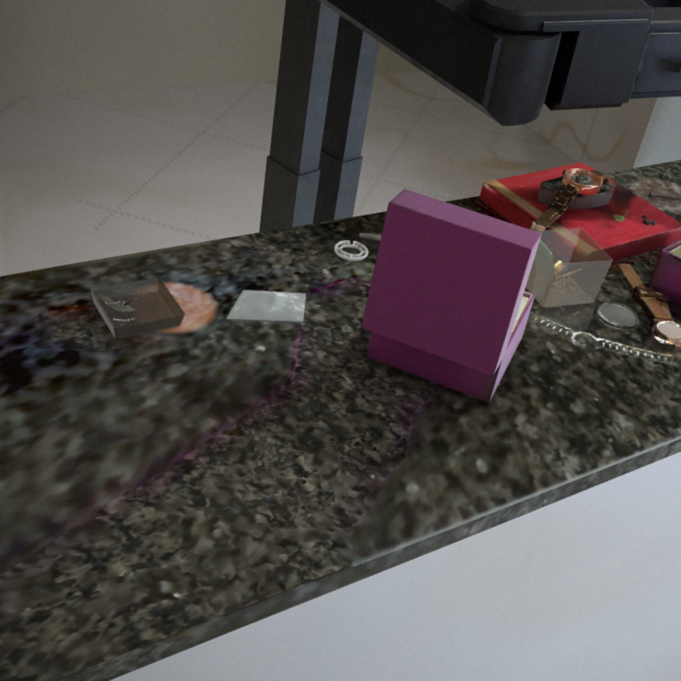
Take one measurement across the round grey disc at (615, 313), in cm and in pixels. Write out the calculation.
True size ~ 3.9 cm
Endpoints: (597, 309), (638, 319)
Size in the image = sqrt((638 - 597)**2 + (319 - 309)**2) = 42 px
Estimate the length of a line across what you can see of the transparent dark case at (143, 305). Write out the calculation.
True size ~ 6.4 cm
Endpoints: (101, 314), (175, 299)
Size in the image = sqrt((175 - 101)**2 + (314 - 299)**2) = 76 px
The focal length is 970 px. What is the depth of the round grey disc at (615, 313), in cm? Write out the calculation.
Depth = focal length * true size / size in the image = 970 * 3.9 / 42 = 90.1 cm
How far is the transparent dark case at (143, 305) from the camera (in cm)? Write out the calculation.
Depth = focal length * true size / size in the image = 970 * 6.4 / 76 = 81.7 cm
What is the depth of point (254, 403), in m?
0.756
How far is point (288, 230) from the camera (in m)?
0.976
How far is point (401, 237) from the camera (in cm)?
72.0
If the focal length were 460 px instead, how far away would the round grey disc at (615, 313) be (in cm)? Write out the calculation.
Depth = focal length * true size / size in the image = 460 * 3.9 / 42 = 42.7 cm
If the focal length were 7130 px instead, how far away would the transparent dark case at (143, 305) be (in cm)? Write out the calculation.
Depth = focal length * true size / size in the image = 7130 * 6.4 / 76 = 600.4 cm
